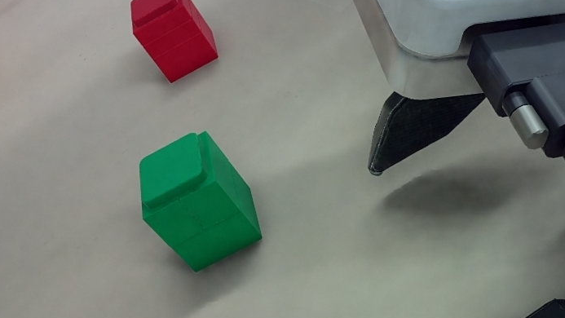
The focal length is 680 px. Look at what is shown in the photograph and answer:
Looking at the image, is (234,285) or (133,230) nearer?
(234,285)

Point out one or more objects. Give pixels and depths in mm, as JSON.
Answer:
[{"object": "red block", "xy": [178, 51], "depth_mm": 378}, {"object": "green block", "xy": [201, 223], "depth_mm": 265}]

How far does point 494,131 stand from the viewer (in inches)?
10.16

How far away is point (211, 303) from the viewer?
26.7 cm

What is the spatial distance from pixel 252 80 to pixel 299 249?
0.121 meters

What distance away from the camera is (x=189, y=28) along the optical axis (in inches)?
14.57

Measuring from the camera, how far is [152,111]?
0.380 metres

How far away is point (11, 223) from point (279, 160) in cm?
16.1

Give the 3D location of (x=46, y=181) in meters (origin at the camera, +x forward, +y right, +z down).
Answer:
(0.381, -0.131, 0.012)

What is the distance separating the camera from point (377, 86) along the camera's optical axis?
307 millimetres

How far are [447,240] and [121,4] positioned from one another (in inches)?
13.56

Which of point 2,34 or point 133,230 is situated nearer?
point 133,230

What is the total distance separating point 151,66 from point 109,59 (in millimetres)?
47

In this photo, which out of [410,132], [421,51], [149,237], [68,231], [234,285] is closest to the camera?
[421,51]

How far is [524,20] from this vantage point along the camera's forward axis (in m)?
0.124

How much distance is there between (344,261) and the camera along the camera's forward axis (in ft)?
0.823

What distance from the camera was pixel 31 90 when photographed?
1.531 ft

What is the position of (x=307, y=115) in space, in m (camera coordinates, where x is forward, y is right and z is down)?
(0.316, 0.012, -0.020)
